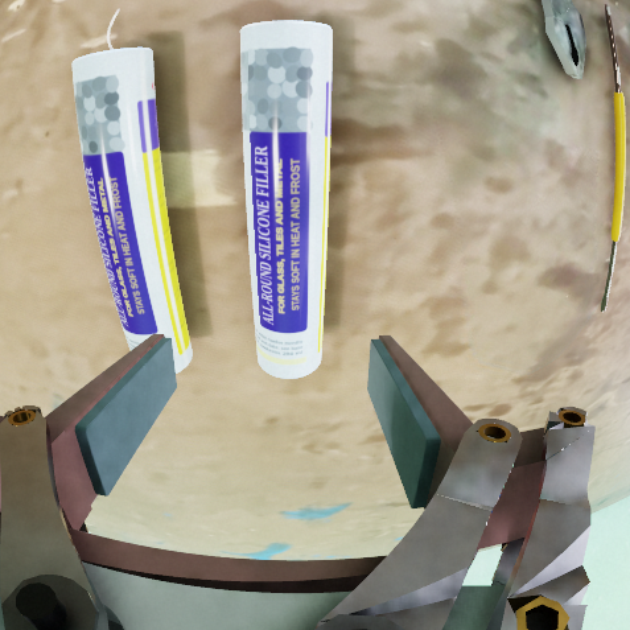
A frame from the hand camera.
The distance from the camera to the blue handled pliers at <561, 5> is 13.5 centimeters.
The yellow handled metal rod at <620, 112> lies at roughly 17.8 centimeters from the camera.
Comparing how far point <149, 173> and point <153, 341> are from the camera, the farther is point <149, 173>.
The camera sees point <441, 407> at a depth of 7.6 centimeters.
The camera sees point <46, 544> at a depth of 2.9 centimeters.
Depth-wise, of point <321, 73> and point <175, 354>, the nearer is point <321, 73>.
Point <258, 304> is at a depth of 22.6 centimeters.
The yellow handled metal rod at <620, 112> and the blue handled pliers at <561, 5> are 9.4 centimeters apart.
